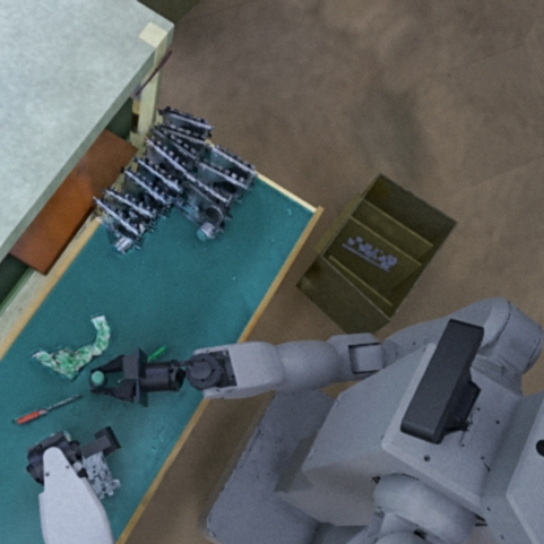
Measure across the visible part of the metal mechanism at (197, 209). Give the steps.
Real size ≈ 11.3 cm
Edge pixels: (183, 198), (224, 231)
Size in pixels = √((224 - 183)² + (231 - 198)²) = 53 px
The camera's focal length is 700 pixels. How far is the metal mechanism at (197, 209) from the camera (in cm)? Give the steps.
Distance from the camera = focal length × real size / size in pixels = 700 × 11.3 / 53 = 149.2 cm
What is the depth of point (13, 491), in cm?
129.2
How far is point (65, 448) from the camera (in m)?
1.016
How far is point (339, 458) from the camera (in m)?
1.149
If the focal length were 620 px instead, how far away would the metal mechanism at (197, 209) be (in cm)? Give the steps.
Distance from the camera = focal length × real size / size in pixels = 620 × 11.3 / 53 = 132.2 cm
